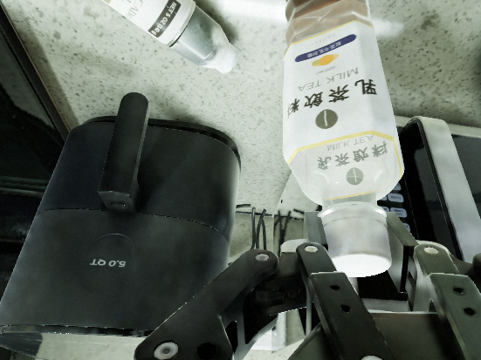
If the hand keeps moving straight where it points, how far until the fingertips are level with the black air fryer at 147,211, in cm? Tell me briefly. 20.8 cm from the fingertips.
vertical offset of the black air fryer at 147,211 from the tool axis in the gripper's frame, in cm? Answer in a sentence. It's 8.2 cm down.
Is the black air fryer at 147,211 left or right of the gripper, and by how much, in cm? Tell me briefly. 20.0 cm left, roughly.
